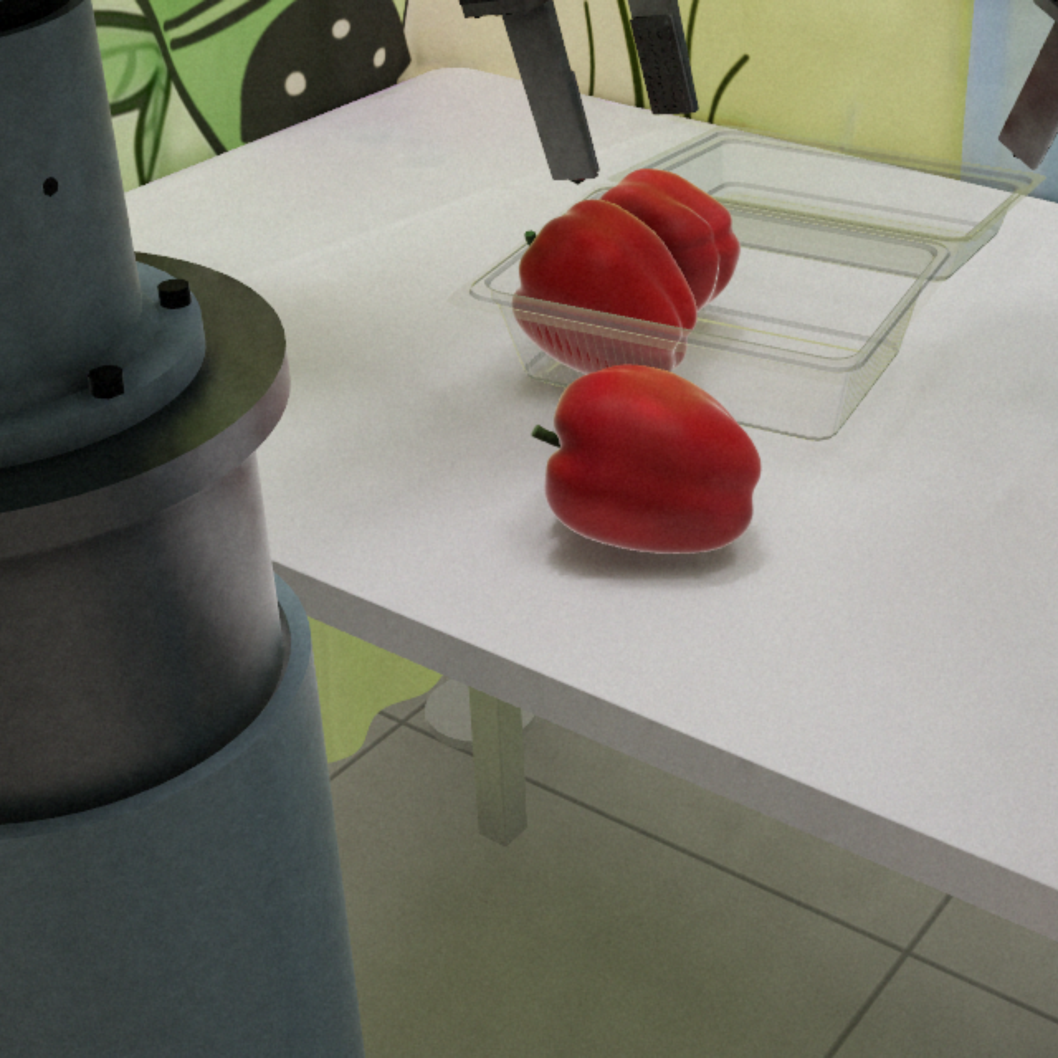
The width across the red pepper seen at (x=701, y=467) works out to 10.5 centimetres.
